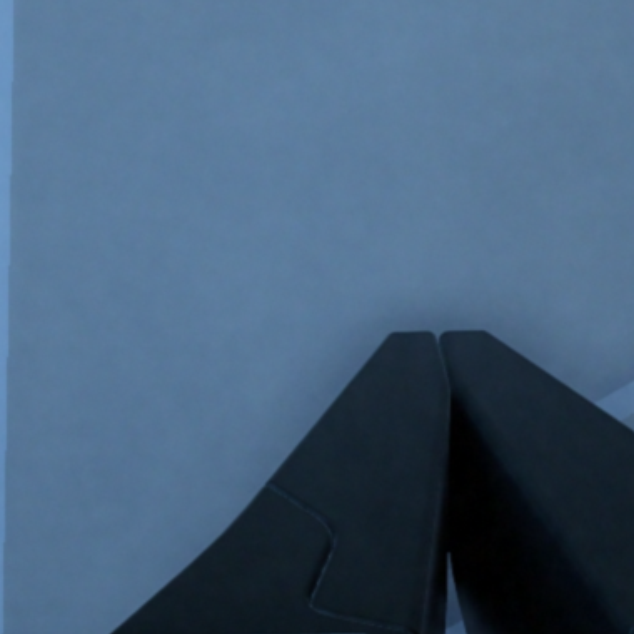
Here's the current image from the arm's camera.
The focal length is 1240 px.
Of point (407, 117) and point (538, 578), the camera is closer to point (538, 578).
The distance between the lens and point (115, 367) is 5.1 in.
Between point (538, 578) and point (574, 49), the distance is 3.1 in.
